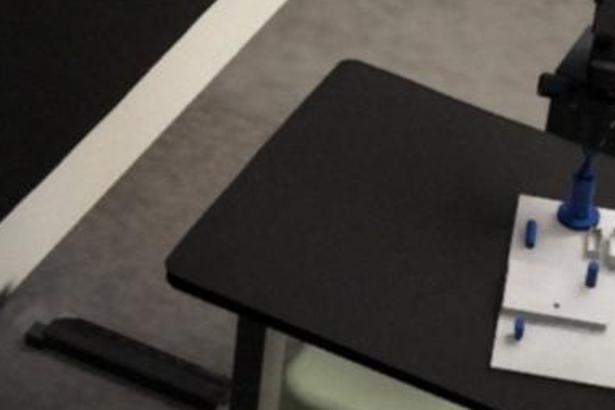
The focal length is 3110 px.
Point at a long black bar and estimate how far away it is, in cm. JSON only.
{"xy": [89, 347], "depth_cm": 545.1}
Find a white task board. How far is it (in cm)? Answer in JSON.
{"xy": [601, 341], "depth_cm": 436.9}
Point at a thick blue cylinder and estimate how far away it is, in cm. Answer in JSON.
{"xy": [578, 205], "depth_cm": 454.0}
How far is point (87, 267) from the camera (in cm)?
566.9
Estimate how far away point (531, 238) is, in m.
4.50
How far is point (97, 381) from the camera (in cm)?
543.8
